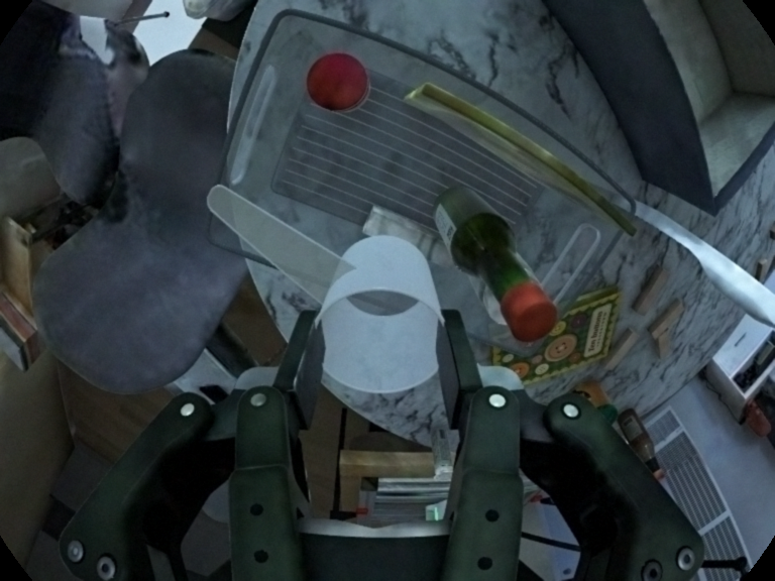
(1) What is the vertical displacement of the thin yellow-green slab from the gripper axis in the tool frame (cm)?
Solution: Up by 6.9cm
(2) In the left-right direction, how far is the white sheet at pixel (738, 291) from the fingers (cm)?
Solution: Right by 25.6cm
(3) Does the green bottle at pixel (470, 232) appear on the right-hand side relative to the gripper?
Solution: Yep
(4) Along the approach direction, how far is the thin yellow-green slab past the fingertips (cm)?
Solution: 4.5cm
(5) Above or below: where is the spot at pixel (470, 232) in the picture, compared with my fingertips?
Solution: Above
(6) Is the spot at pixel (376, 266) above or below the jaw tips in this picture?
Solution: Above
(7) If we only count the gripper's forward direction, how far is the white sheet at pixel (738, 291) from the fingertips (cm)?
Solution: 1.6cm
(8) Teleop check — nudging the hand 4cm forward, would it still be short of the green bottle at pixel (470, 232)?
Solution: Yep
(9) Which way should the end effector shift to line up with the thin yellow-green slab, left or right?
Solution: Right
